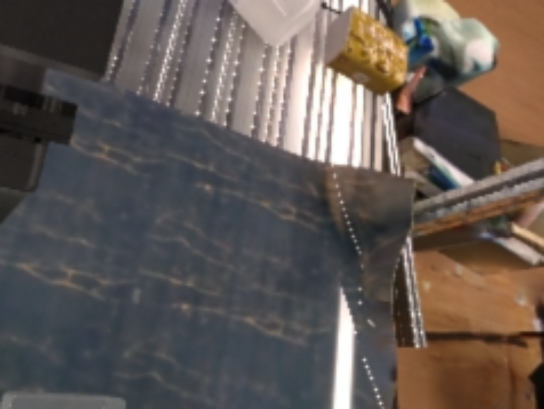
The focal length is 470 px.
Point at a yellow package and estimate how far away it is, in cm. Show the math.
Position in the image: (385, 65)
Edges: (328, 29), (406, 72)
Apparent size = √((406 − 328)² + (72 − 29)²) = 89 px
Actual size ≈ 13.6 cm
Distance from the camera = focal length × actual size ÷ apparent size = 470 × 13.6 ÷ 89 = 71.8 cm
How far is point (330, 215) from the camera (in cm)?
63.9
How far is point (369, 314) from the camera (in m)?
0.605
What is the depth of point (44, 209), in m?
0.493
